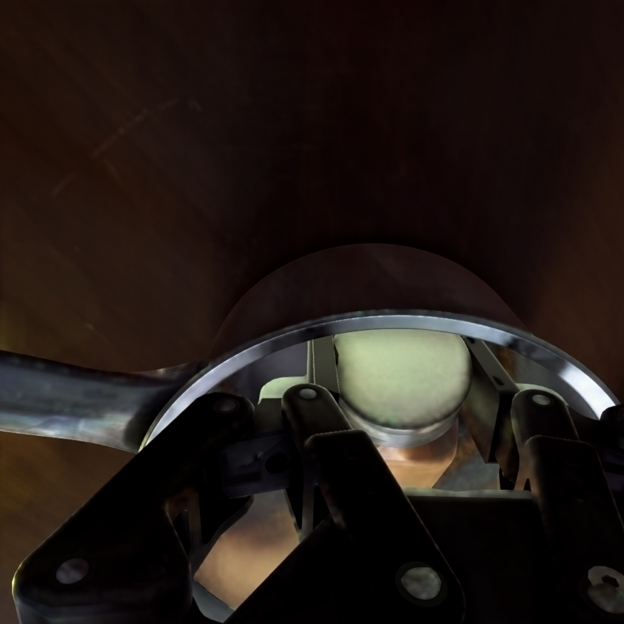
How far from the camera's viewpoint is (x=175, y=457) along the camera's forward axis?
0.100 meters

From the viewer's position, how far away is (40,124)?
0.185 metres

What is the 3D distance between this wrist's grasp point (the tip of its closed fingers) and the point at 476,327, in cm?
4.6

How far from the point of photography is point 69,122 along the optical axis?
0.185 metres

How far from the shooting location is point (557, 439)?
0.336 ft

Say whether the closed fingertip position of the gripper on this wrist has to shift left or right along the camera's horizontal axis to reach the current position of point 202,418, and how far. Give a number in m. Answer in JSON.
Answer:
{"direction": "left", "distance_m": 0.048}

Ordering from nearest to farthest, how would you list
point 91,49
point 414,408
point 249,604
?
1. point 249,604
2. point 414,408
3. point 91,49

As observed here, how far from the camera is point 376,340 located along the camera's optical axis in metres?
0.159

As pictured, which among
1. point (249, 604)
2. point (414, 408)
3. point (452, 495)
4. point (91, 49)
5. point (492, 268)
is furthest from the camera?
point (492, 268)

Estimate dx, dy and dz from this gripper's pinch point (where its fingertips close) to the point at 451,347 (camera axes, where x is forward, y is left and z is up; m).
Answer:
(-0.015, -0.016, 0.005)

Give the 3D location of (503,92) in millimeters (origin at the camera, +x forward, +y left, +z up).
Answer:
(179, -64, 73)

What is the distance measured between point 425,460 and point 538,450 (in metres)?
0.067

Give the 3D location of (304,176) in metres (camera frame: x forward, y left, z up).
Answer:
(0.193, 0.003, 0.049)

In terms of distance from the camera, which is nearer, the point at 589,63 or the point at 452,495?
the point at 452,495

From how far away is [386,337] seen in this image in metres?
0.159

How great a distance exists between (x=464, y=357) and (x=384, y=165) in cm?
7.7

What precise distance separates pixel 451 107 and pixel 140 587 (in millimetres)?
167

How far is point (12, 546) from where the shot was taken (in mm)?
297

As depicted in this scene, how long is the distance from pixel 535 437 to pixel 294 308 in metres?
0.075

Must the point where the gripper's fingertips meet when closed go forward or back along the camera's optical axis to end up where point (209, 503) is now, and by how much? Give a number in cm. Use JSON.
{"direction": "back", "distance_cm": 5.1}

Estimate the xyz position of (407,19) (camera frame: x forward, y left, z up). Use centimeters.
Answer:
(16.8, -3.0, 9.2)

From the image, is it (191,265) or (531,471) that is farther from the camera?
(191,265)

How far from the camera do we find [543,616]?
0.242 feet

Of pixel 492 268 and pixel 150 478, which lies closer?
pixel 150 478

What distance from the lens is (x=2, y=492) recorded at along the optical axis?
0.906 feet

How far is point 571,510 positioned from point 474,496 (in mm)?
18
